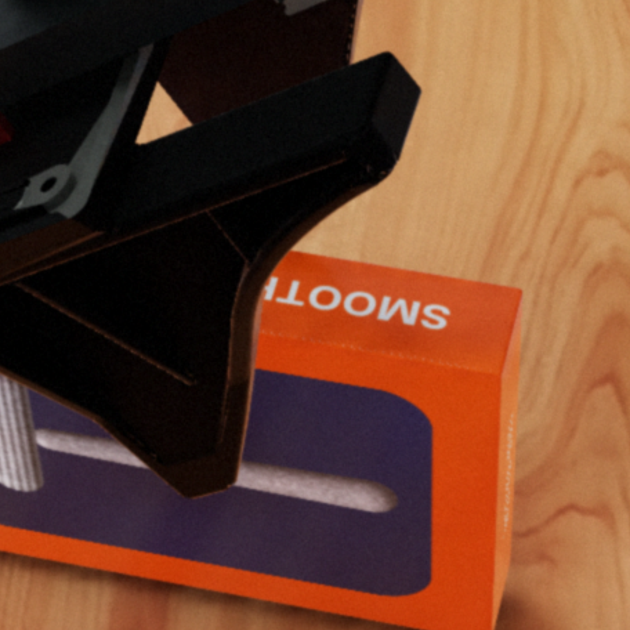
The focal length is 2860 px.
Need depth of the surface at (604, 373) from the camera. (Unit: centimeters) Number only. 72.3
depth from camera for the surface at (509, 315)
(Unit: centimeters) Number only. 59.2
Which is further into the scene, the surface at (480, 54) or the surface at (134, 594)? surface at (480, 54)
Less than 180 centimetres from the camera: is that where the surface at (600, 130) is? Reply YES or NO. YES
